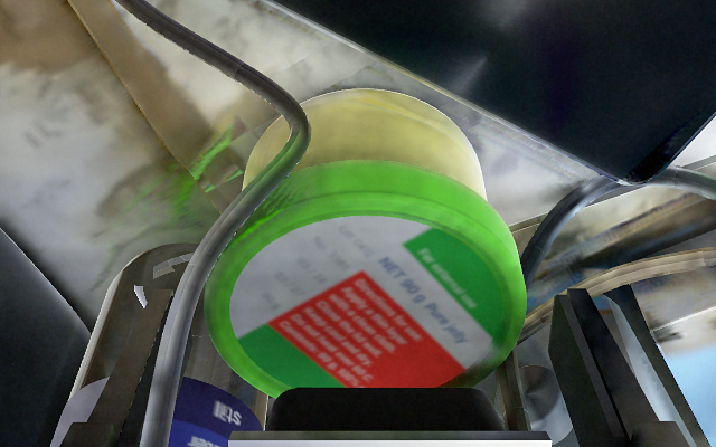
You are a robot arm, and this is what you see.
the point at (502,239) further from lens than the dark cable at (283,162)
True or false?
true

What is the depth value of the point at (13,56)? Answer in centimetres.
Depth: 18.4 cm.

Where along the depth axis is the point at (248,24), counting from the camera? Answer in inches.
That's 6.7 in.

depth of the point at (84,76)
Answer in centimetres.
About 18.8 cm from the camera.

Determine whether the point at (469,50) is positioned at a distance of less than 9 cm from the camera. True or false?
false

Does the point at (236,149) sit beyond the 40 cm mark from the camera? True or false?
false

